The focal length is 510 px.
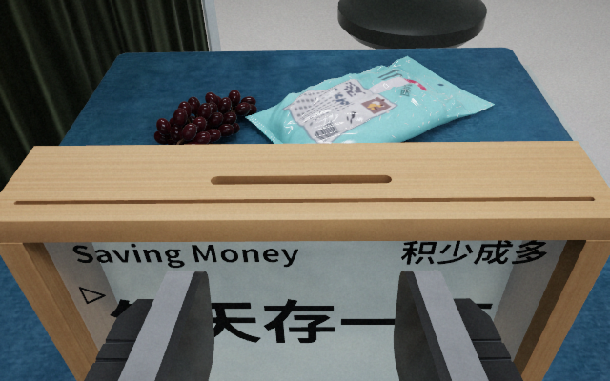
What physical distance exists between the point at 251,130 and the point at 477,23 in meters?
1.10

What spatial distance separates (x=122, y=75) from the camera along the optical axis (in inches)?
29.81

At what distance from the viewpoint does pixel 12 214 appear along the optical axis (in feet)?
0.60

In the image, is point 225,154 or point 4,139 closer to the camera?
point 225,154

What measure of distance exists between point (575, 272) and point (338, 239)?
0.09 metres

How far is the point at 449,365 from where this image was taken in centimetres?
7.2

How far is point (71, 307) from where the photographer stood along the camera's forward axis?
22.3 centimetres

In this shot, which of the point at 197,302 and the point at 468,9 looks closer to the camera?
the point at 197,302

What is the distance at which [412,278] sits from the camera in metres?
0.09

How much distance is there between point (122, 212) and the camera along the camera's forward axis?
0.596 ft

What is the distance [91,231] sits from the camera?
18.2 cm

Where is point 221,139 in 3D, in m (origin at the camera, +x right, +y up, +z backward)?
(-0.102, 0.063, -0.624)

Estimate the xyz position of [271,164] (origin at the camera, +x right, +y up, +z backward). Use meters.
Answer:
(-0.013, 0.010, -0.201)

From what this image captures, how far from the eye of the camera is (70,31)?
0.89 m

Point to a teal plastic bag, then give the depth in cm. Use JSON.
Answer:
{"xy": [333, 114], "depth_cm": 59.3}

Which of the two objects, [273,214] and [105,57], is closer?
[273,214]

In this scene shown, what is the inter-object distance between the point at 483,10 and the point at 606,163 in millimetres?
722

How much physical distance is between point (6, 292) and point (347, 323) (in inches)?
14.17
